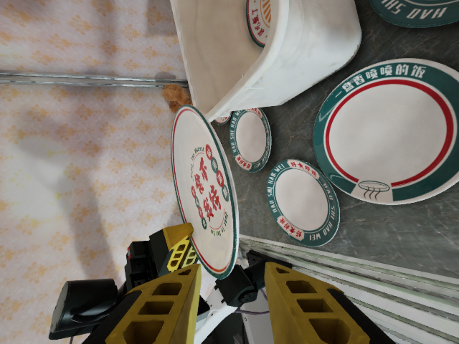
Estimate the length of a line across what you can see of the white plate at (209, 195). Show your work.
Real size ≈ 16.3 cm
Edge pixels: (188, 104), (223, 278)
Size in pixels = sqrt((223 - 188)^2 + (278 - 104)^2) = 177 px
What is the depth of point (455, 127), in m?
0.195
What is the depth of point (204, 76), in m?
0.355
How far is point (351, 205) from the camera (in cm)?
31.5
